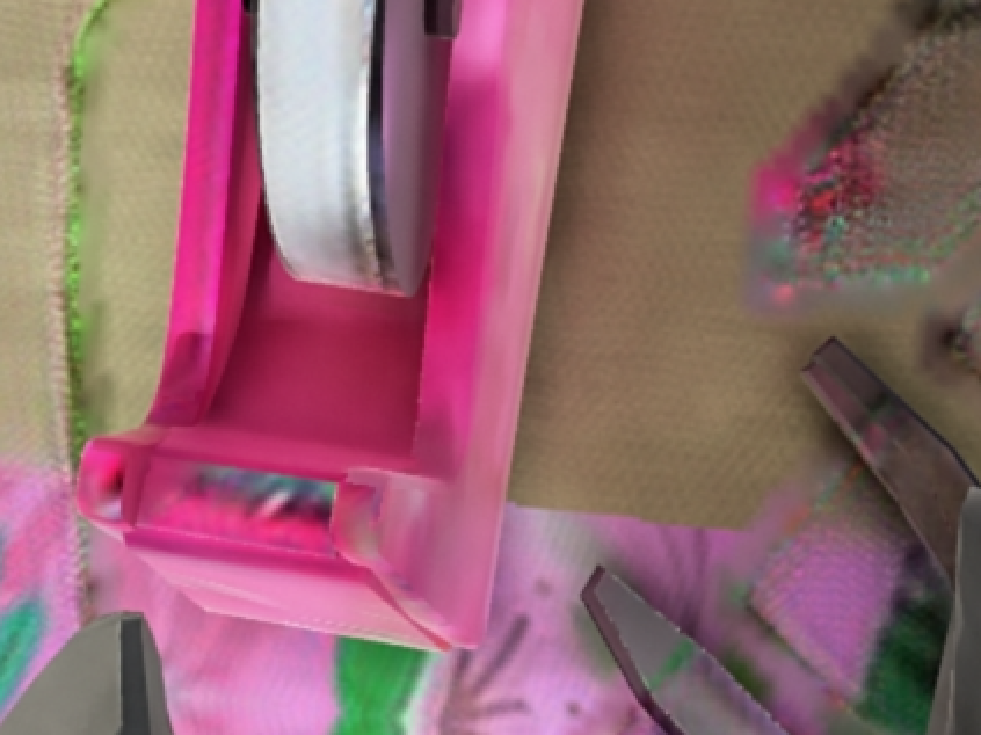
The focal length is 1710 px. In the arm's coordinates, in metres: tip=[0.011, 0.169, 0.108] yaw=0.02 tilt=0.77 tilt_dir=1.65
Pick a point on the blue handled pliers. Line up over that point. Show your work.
Blue handled pliers: pixel (917, 478)
Where the gripper would land: (626, 663)
Offset right in the image ≈ 0.051 m
Offset up in the image ≈ 0.030 m
Image right, in the arm's axes = (cos(yaw), sin(yaw)) = (cos(0.02), sin(0.02)) = (1.000, 0.020)
Image up, in the arm's axes = (-sin(yaw), cos(yaw)) = (-0.020, 1.000)
Move = offset right × image right + offset up × image up = 0.051 × (1.000, 0.020) + 0.030 × (-0.020, 1.000) = (0.050, 0.031) m
Target = tip + move = (0.011, 0.169) + (0.050, 0.031) = (0.061, 0.200) m
Distance to move = √(0.050² + 0.031²) = 0.059 m
Lined up to begin with (within 0.02 m)? 0.059 ≥ 0.02, so no
